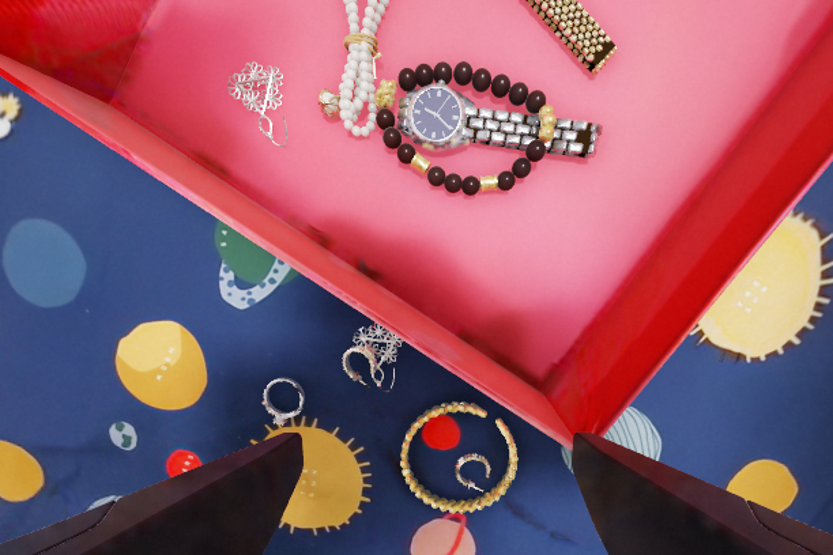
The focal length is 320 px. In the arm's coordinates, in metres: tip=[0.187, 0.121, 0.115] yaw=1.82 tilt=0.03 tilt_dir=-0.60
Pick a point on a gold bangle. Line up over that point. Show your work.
Gold bangle: at (468, 503)
Going straight down, the gripper lands at: (445, 363)
Gap right in the picture ~ 0.012 m
Gap up in the picture ~ -0.073 m
Picture right, in the arm's axes = (cos(yaw), sin(yaw)) = (cos(1.82), sin(1.82)) = (-0.247, 0.969)
Picture up, in the arm's axes = (-sin(yaw), cos(yaw)) = (-0.969, -0.247)
Move = gap right * picture right + gap up * picture up = 0.012 * (-0.247, 0.969) + (-0.073) * (-0.969, -0.247) = (0.068, 0.030) m
New position = tip + move = (0.187, 0.121) + (0.068, 0.030) = (0.255, 0.151) m
Distance to move = sqrt(0.068**2 + 0.030**2) = 0.074 m
Already lined up (within 0.02 m)? 0.074 >= 0.02, so no
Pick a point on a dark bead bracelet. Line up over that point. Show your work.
Dark bead bracelet: at (509, 177)
Going straight down, the gripper lands at: (445, 363)
Gap right in the picture ~ 0.028 m
Gap up in the picture ~ 0.084 m
Picture right, in the arm's axes = (cos(yaw), sin(yaw)) = (cos(1.82), sin(1.82)) = (-0.247, 0.969)
Picture up, in the arm's axes = (-sin(yaw), cos(yaw)) = (-0.969, -0.247)
Move = gap right * picture right + gap up * picture up = 0.028 * (-0.247, 0.969) + 0.084 * (-0.969, -0.247) = (-0.088, 0.006) m
New position = tip + move = (0.187, 0.121) + (-0.088, 0.006) = (0.099, 0.127) m
Distance to move = sqrt((-0.088)**2 + 0.006**2) = 0.088 m
Already lined up (within 0.02 m)? 0.088 >= 0.02, so no
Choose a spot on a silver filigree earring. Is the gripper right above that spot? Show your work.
Silver filigree earring: at (272, 79)
Going straight down, the gripper lands at: (445, 363)
Gap right in the picture ~ -0.072 m
Gap up in the picture ~ 0.126 m
Picture right, in the arm's axes = (cos(yaw), sin(yaw)) = (cos(1.82), sin(1.82)) = (-0.247, 0.969)
Picture up, in the arm's axes = (-sin(yaw), cos(yaw)) = (-0.969, -0.247)
Move = gap right * picture right + gap up * picture up = -0.072 * (-0.247, 0.969) + 0.126 * (-0.969, -0.247) = (-0.104, -0.101) m
New position = tip + move = (0.187, 0.121) + (-0.104, -0.101) = (0.083, 0.020) m
Distance to move = sqrt((-0.104)**2 + (-0.101)**2) = 0.145 m
Lined up (within 0.02 m)? 0.145 >= 0.02, so no
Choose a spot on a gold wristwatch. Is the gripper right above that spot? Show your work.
Gold wristwatch: at (550, 7)
Going straight down, the gripper lands at: (445, 363)
Gap right in the picture ~ 0.042 m
Gap up in the picture ~ 0.147 m
Picture right, in the arm's axes = (cos(yaw), sin(yaw)) = (cos(1.82), sin(1.82)) = (-0.247, 0.969)
Picture up, in the arm's axes = (-sin(yaw), cos(yaw)) = (-0.969, -0.247)
Move = gap right * picture right + gap up * picture up = 0.042 * (-0.247, 0.969) + 0.147 * (-0.969, -0.247) = (-0.153, 0.004) m
New position = tip + move = (0.187, 0.121) + (-0.153, 0.004) = (0.034, 0.125) m
Distance to move = sqrt((-0.153)**2 + 0.004**2) = 0.153 m
Lined up (within 0.02 m)? 0.153 >= 0.02, so no
